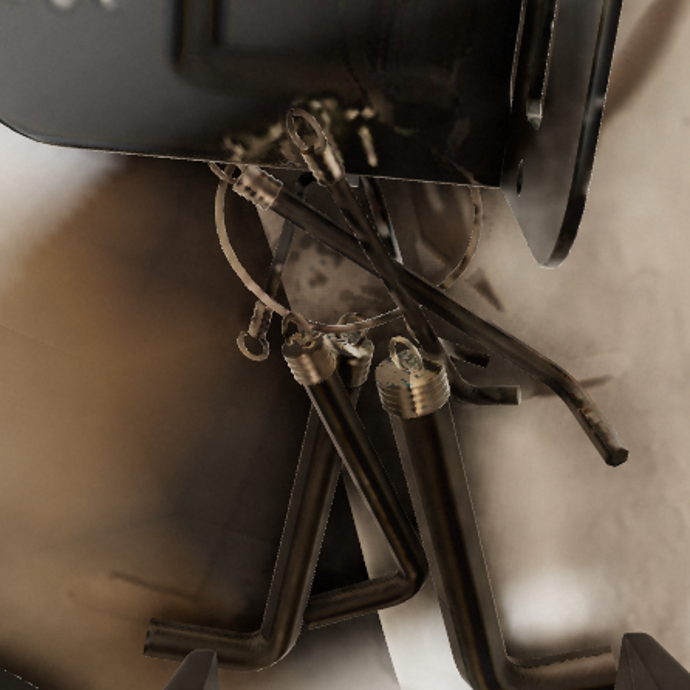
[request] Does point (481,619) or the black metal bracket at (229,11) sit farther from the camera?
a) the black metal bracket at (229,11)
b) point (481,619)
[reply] b
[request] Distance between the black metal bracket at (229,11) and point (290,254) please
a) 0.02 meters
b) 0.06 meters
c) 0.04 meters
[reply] c
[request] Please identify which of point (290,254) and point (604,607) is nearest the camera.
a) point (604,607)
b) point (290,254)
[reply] b
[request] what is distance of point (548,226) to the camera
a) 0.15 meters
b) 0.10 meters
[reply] b
